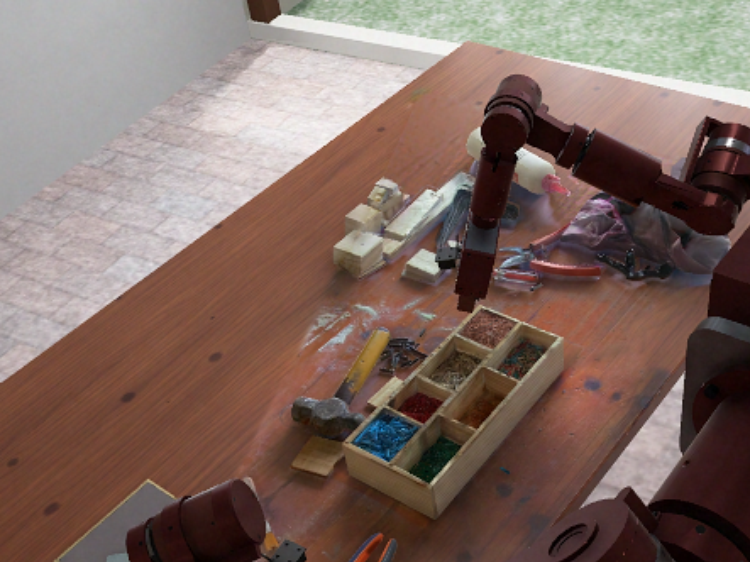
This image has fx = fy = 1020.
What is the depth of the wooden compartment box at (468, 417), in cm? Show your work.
True size ≈ 15.3 cm
Opposite edges: (414, 370), (499, 443)
Size in the image = √((499 − 414)² + (443 − 370)²) = 112 px
Distance = focal length × true size ÷ size in the image = 1020 × 15.3 ÷ 112 = 139.3 cm
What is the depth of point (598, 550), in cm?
59.7
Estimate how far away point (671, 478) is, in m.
0.70
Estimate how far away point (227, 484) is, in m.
0.84
